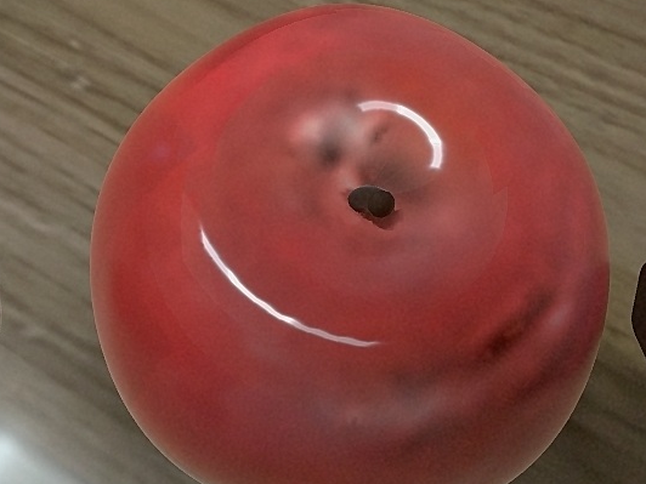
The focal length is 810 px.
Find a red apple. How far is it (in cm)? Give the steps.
Pixel: (347, 273)
Edges: (90, 259), (609, 259)
Apparent size = 609 - 90 = 519 px
Real size ≈ 6.2 cm
Distance = focal length × real size / apparent size = 810 × 6.2 / 519 = 9.7 cm
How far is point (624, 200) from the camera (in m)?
0.167
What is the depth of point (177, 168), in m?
0.094
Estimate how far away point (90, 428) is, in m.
0.150
